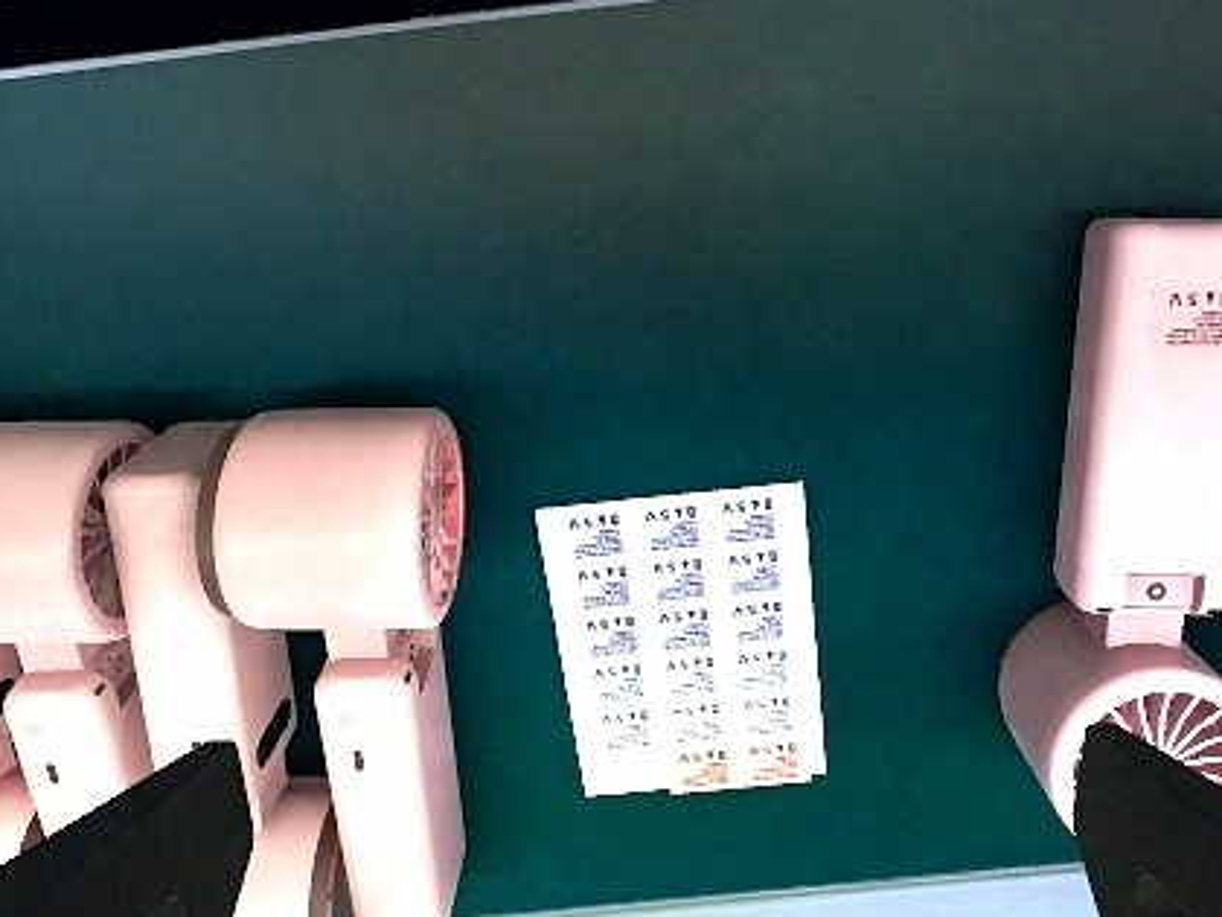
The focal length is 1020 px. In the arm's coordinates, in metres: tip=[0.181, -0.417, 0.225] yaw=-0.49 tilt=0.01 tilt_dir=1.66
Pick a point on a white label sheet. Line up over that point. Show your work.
White label sheet: at (656, 653)
Going straight down, the gripper lands at: (671, 277)
Error right in the image ≈ -0.006 m
Error up in the image ≈ -0.127 m
Image right, in the arm's axes = (cos(yaw), sin(yaw)) = (cos(-0.49), sin(-0.49)) = (0.882, -0.471)
Image up, in the arm's axes = (-sin(yaw), cos(yaw)) = (0.471, 0.882)
Move = error right · image right + error up · image up = -0.006 · (0.882, -0.471) + (-0.127) · (0.471, 0.882) = (-0.065, -0.109) m
New position = tip + move = (0.181, -0.417) + (-0.065, -0.109) = (0.116, -0.526) m
Distance to move = √((-0.065)² + (-0.109)²) = 0.127 m
Lined up to begin with (within 0.02 m)? 0.127 ≥ 0.02, so no
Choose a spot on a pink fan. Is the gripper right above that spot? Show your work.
Pink fan: at (344, 542)
Going straight down, the gripper lands at: (671, 277)
Error right in the image ≈ -0.082 m
Error up in the image ≈ -0.050 m
Image right, in the arm's axes = (cos(yaw), sin(yaw)) = (cos(-0.49), sin(-0.49)) = (0.882, -0.471)
Image up, in the arm's axes = (-sin(yaw), cos(yaw)) = (0.471, 0.882)
Move = error right · image right + error up · image up = -0.082 · (0.882, -0.471) + (-0.050) · (0.471, 0.882) = (-0.096, -0.005) m
New position = tip + move = (0.181, -0.417) + (-0.096, -0.005) = (0.085, -0.422) m
Distance to move = √((-0.096)² + (-0.005)²) = 0.096 m
Lined up (within 0.02 m)? 0.096 ≥ 0.02, so no
